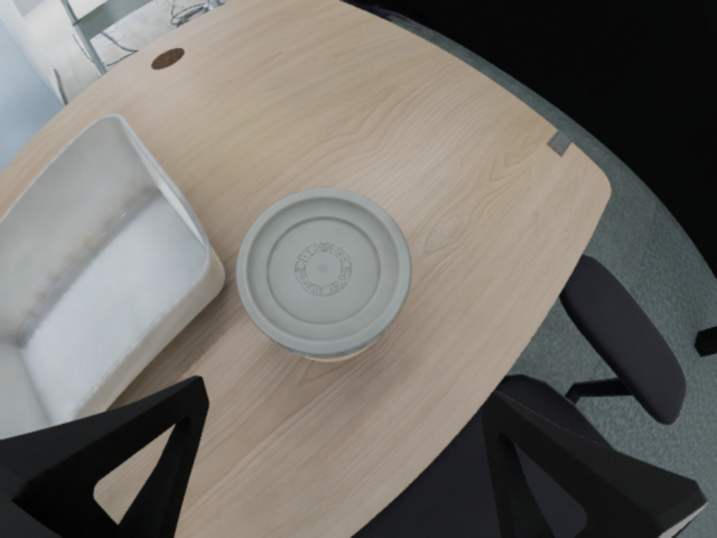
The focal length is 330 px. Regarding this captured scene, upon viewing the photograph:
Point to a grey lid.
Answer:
(341, 287)

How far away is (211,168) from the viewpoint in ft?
0.848

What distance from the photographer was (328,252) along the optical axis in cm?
15.2

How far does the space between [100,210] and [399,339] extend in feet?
0.867

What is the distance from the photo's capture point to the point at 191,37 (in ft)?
1.106

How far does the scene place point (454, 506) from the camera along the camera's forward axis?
12.06 inches

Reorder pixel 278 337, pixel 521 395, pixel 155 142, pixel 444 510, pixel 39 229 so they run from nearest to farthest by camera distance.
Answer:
1. pixel 278 337
2. pixel 39 229
3. pixel 155 142
4. pixel 444 510
5. pixel 521 395

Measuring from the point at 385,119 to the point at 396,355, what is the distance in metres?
0.211

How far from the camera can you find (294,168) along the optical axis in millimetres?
261

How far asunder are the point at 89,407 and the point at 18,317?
0.146 meters

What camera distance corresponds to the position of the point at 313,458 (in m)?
0.188

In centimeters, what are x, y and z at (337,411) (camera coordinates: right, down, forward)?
(-1.3, 9.3, 20.0)

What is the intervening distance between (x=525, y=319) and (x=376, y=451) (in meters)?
0.145

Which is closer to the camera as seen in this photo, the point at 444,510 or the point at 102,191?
the point at 102,191

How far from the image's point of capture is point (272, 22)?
0.347 metres

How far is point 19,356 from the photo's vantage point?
0.177 metres

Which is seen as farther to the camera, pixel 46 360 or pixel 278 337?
pixel 46 360

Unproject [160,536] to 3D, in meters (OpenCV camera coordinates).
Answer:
(-0.057, 0.077, 0.060)
